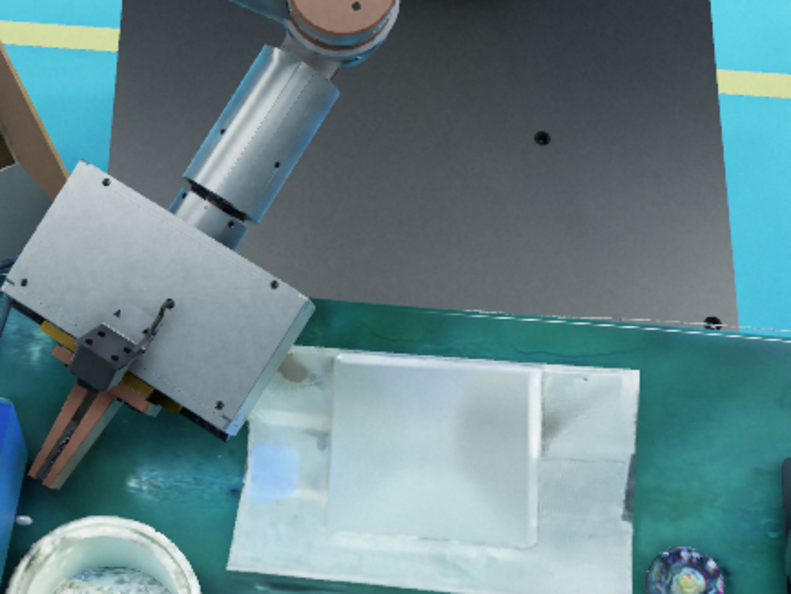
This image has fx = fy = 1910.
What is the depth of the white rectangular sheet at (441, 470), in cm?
103.3
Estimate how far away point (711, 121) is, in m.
1.46
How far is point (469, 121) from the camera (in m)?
1.47
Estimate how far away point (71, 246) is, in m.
1.01
